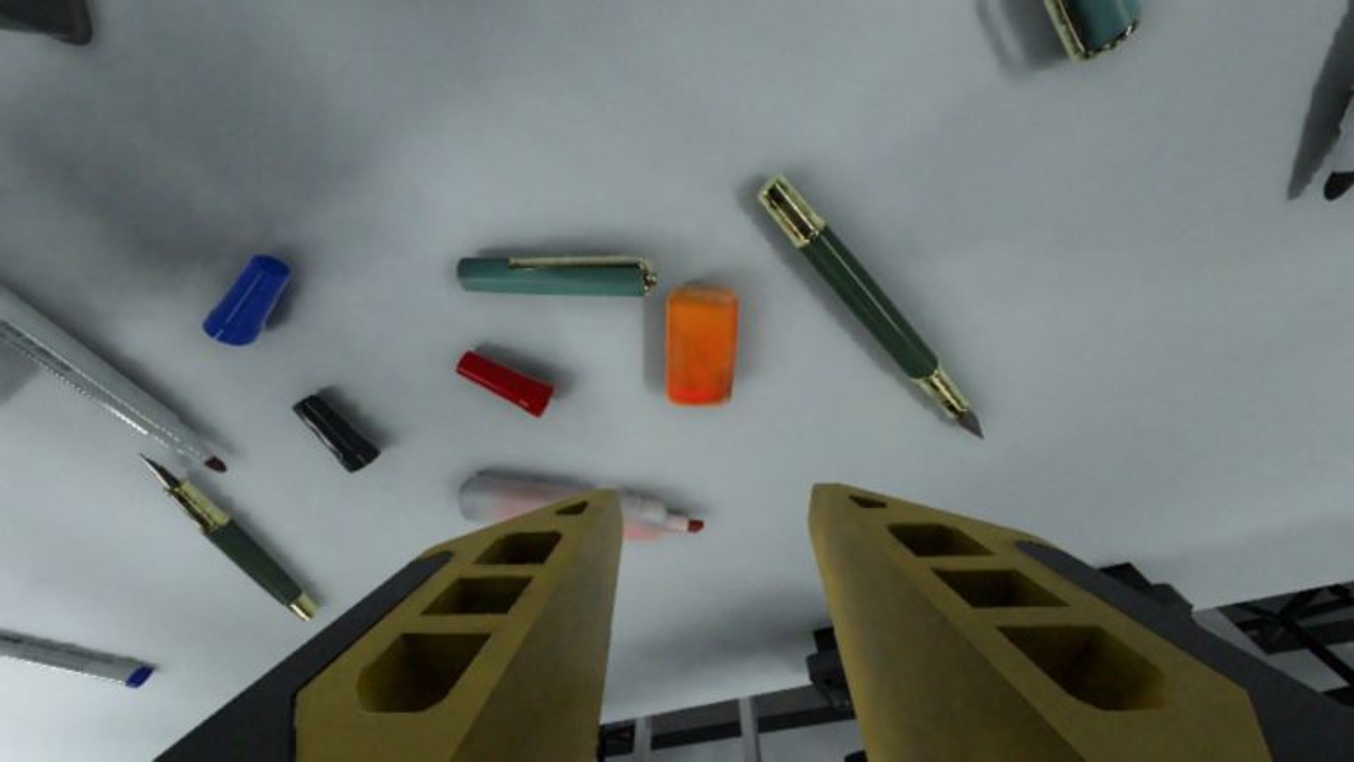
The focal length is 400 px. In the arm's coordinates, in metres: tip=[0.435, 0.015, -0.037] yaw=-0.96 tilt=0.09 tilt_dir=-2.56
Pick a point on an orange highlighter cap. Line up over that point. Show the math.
Orange highlighter cap: pixel (711, 309)
Where the gripper would land: (704, 369)
Error right in the picture ≈ 0.002 m
Error up in the picture ≈ 0.023 m
Picture right, in the arm's axes = (cos(yaw), sin(yaw)) = (cos(-0.96), sin(-0.96)) = (0.574, -0.819)
Picture up, in the arm's axes = (-sin(yaw), cos(yaw)) = (0.819, 0.574)
Move = error right · picture right + error up · picture up = 0.002 · (0.574, -0.819) + 0.023 · (0.819, 0.574) = (0.020, 0.012) m
Goal = tip + move = (0.435, 0.015) + (0.020, 0.012) = (0.455, 0.027) m
Length of the move = √(0.020² + 0.012²) = 0.023 m
Lined up before moving (within 0.02 m)? 0.023 ≥ 0.02, so no
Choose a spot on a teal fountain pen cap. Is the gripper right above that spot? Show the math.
Teal fountain pen cap: pixel (506, 272)
Where the gripper would land: (704, 369)
Error right in the picture ≈ -0.062 m
Error up in the picture ≈ 0.037 m
Picture right, in the arm's axes = (cos(yaw), sin(yaw)) = (cos(-0.96), sin(-0.96)) = (0.574, -0.819)
Picture up, in the arm's axes = (-sin(yaw), cos(yaw)) = (0.819, 0.574)
Move = error right · picture right + error up · picture up = -0.062 · (0.574, -0.819) + 0.037 · (0.819, 0.574) = (-0.005, 0.072) m
Goal = tip + move = (0.435, 0.015) + (-0.005, 0.072) = (0.430, 0.087) m
Length of the move = √((-0.005)² + 0.072²) = 0.072 m
Lined up (within 0.02 m)? 0.072 ≥ 0.02, so no
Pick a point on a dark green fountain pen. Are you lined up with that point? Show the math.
Dark green fountain pen: pixel (914, 357)
Where the gripper would land: (704, 369)
Error right in the picture ≈ 0.075 m
Error up in the picture ≈ 0.000 m
Picture right, in the arm's axes = (cos(yaw), sin(yaw)) = (cos(-0.96), sin(-0.96)) = (0.574, -0.819)
Picture up, in the arm's axes = (-sin(yaw), cos(yaw)) = (0.819, 0.574)
Move = error right · picture right + error up · picture up = 0.075 · (0.574, -0.819) + 0.000 · (0.819, 0.574) = (0.043, -0.061) m
Goal = tip + move = (0.435, 0.015) + (0.043, -0.061) = (0.478, -0.046) m
Length of the move = √(0.043² + (-0.061)²) = 0.075 m
Lined up (within 0.02 m)? 0.075 ≥ 0.02, so no
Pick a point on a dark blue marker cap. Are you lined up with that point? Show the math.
Dark blue marker cap: pixel (235, 306)
Where the gripper would land: (704, 369)
Error right in the picture ≈ -0.156 m
Error up in the picture ≈ 0.031 m
Picture right, in the arm's axes = (cos(yaw), sin(yaw)) = (cos(-0.96), sin(-0.96)) = (0.574, -0.819)
Picture up, in the arm's axes = (-sin(yaw), cos(yaw)) = (0.819, 0.574)
Move = error right · picture right + error up · picture up = -0.156 · (0.574, -0.819) + 0.031 · (0.819, 0.574) = (-0.064, 0.146) m
Goal = tip + move = (0.435, 0.015) + (-0.064, 0.146) = (0.371, 0.161) m
Length of the move = √((-0.064)² + 0.146²) = 0.159 m
Lined up (within 0.02 m)? 0.159 ≥ 0.02, so no
